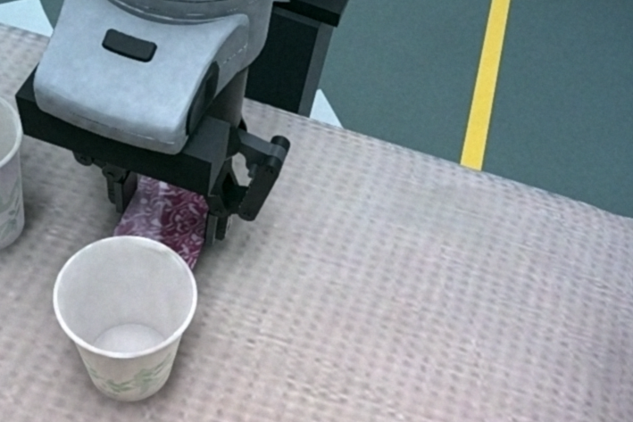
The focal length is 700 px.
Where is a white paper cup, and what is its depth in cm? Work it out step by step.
Location: (119, 282)
Edge pixels: (94, 242), (169, 374)
Apparent size = √((169 - 94)² + (374 - 242)²) = 152 px
True size ≈ 8.9 cm
Depth = focal length × true size / apparent size = 700 × 8.9 / 152 = 41.0 cm
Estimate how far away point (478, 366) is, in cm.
47.9
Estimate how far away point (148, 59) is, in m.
0.284
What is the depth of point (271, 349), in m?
0.458
